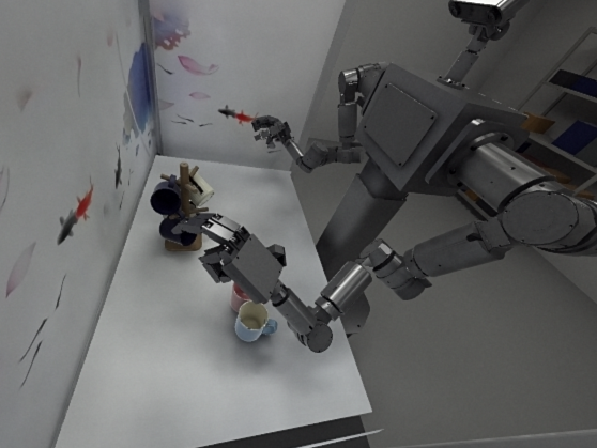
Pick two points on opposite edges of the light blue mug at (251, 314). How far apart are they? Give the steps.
Physical span ≈ 9.6 cm
Endpoints: (247, 301), (259, 335)
Span in the image = sqrt((259 - 247)^2 + (335 - 301)^2) = 36 px
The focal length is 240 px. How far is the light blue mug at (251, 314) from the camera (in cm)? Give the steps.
Distance from the camera = focal length * physical span / span in the image = 240 * 9.6 / 36 = 64.0 cm
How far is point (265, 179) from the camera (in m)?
1.255
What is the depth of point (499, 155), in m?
0.465
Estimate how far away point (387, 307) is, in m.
1.754
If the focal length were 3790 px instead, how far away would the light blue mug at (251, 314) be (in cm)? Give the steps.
Distance from the camera = focal length * physical span / span in the image = 3790 * 9.6 / 36 = 1010.7 cm
